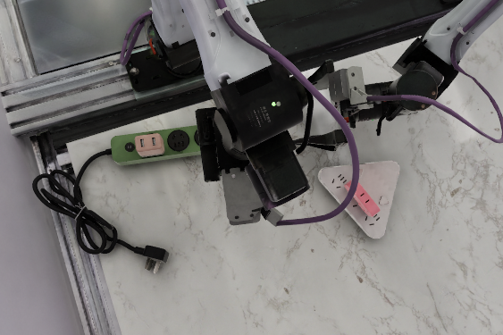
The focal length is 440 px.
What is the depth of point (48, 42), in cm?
77.6
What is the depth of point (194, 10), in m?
0.379
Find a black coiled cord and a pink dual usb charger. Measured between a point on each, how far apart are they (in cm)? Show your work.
Black coiled cord: at (89, 220), depth ≈ 72.6 cm
Pink dual usb charger: at (153, 148), depth ≈ 69.0 cm
Gap across the image ≈ 16.1 cm
Depth gap = 72.6 - 69.0 = 3.6 cm
Straight-line distance = √(gap across the image² + depth gap²) = √(16.1² + 3.6²) = 16.5 cm
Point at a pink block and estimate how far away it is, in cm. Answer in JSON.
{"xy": [364, 202], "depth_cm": 69.2}
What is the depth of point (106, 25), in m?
0.790
